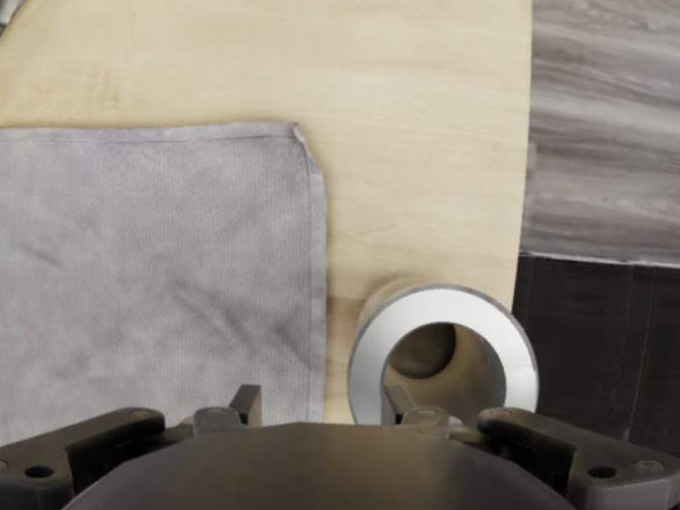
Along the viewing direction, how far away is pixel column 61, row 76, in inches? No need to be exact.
Approximately 16 in
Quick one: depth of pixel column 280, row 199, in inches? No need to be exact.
Approximately 15 in
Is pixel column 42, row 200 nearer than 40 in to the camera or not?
Yes
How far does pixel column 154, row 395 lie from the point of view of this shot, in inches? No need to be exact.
Approximately 16 in
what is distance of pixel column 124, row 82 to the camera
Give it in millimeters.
Approximately 400 mm
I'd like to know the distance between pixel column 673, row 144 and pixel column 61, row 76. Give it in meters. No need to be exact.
Approximately 1.39 m
